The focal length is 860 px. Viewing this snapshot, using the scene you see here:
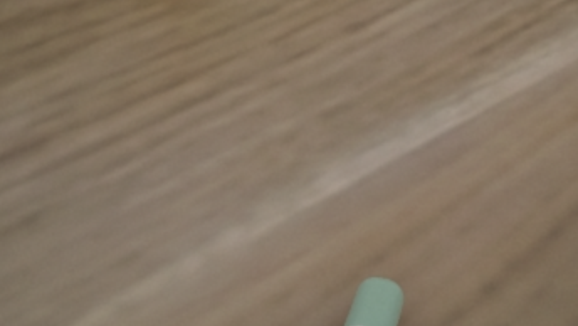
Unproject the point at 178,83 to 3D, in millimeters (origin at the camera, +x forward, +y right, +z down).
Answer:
(172, -22, -16)

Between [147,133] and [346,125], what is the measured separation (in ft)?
0.126

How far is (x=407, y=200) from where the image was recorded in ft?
0.519

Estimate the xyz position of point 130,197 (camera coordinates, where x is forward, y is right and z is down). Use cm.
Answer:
(15.8, -2.9, 0.6)

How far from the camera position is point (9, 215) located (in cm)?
15.6

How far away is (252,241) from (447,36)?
0.062m

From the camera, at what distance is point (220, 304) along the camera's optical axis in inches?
5.82

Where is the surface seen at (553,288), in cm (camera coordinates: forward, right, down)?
(14.9, 4.6, 2.2)

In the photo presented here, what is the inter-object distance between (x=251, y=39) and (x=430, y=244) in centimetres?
5.7

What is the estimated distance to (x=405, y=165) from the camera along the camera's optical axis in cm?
16.2

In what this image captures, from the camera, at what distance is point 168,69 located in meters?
0.173

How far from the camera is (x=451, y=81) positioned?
6.78 inches

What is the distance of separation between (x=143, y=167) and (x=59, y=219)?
0.057 ft

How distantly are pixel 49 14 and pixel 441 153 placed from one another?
0.282 feet

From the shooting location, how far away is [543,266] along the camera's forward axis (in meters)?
0.151

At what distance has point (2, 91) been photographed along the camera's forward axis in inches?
6.71

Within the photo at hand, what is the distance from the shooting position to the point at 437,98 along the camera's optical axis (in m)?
0.170
